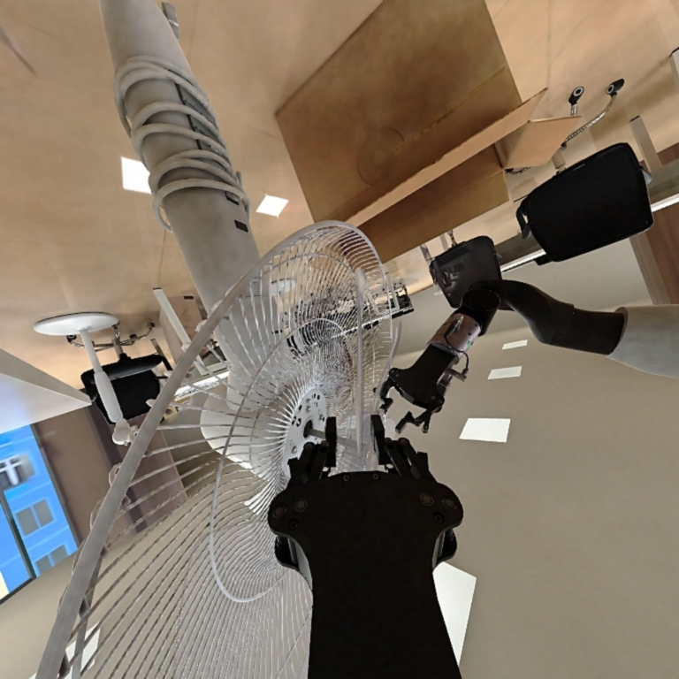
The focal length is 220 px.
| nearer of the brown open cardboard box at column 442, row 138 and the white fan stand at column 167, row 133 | The white fan stand |
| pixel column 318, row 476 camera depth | 12.0 centimeters |
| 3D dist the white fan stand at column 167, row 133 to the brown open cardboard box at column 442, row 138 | 68.2 centimeters |
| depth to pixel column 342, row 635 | 6.6 centimeters |
